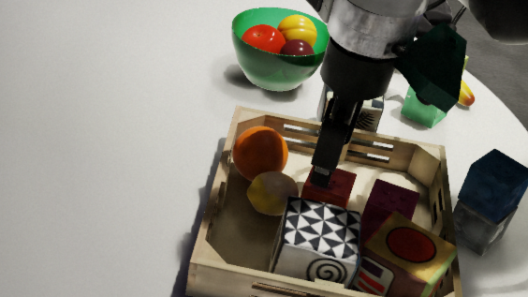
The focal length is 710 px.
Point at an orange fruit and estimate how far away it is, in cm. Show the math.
Position in the image: (261, 143)
Edges: (233, 160), (286, 143)
Size in pixels = √((286 - 233)² + (160 - 143)²) = 56 px
Real size ≈ 6.9 cm
Depth = focal length × real size / size in pixels = 710 × 6.9 / 56 = 87.5 cm
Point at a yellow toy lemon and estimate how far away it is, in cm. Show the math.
Position in the image: (264, 194)
Edges: (256, 209), (287, 175)
Size in pixels = √((287 - 256)² + (209 - 175)²) = 46 px
Real size ≈ 5.5 cm
Depth = focal length × real size / size in pixels = 710 × 5.5 / 46 = 84.9 cm
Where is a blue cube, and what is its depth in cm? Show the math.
Position in the image: (498, 175)
Edges: (478, 211), (510, 157)
Size in pixels = √((510 - 478)² + (211 - 157)²) = 63 px
Real size ≈ 7.5 cm
Depth = focal length × real size / size in pixels = 710 × 7.5 / 63 = 84.5 cm
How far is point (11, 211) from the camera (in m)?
0.82
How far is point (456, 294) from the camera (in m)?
0.73
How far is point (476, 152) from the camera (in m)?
1.03
